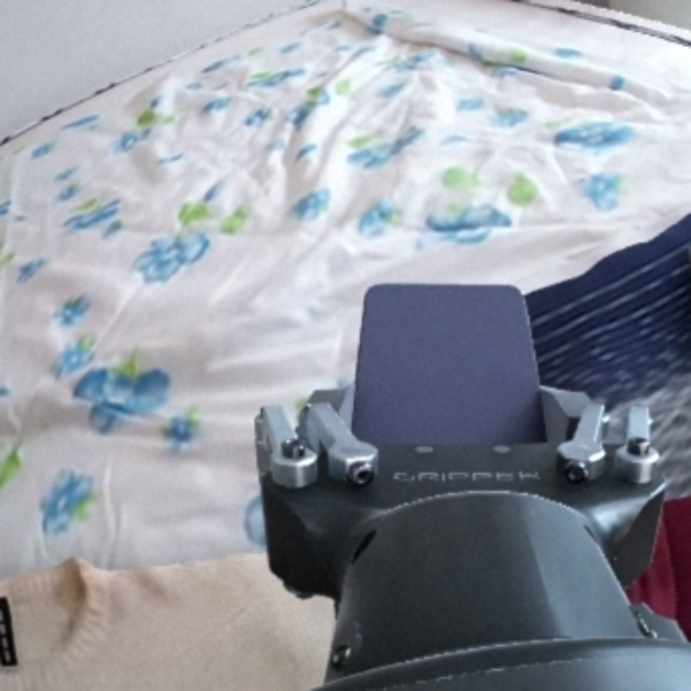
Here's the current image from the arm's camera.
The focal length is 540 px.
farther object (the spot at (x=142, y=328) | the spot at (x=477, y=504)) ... spot at (x=142, y=328)
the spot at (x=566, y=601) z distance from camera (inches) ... 2
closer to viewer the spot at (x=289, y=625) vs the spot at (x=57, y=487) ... spot at (x=289, y=625)
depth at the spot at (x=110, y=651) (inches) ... 12
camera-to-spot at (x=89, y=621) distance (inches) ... 13
